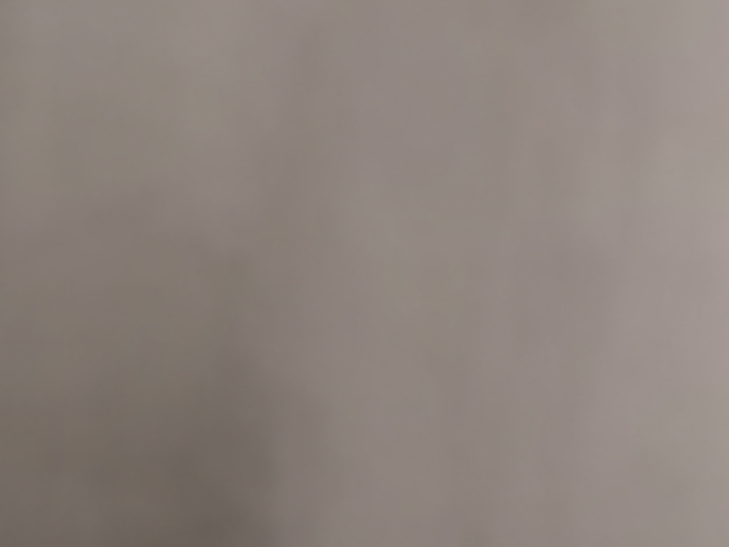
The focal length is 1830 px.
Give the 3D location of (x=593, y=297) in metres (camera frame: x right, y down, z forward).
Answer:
(0.012, 0.001, 0.097)

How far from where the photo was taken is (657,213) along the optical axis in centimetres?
9.7

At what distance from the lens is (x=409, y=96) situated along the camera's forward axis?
94 mm

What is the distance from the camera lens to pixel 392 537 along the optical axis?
0.319 ft

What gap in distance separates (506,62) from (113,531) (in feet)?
0.103

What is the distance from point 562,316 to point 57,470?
27 millimetres

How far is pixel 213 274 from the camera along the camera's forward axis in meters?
0.094

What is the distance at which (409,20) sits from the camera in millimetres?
93

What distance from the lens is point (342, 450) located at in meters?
0.096

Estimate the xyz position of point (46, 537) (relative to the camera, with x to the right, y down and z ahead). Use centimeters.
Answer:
(-1.7, 1.4, 9.5)

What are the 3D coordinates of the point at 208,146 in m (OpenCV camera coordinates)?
(-0.008, -0.006, 0.093)

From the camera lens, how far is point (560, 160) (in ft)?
0.314

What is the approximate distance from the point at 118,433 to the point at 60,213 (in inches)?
0.47

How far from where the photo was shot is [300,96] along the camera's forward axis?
3.66 inches

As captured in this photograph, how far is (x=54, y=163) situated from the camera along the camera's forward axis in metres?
0.092
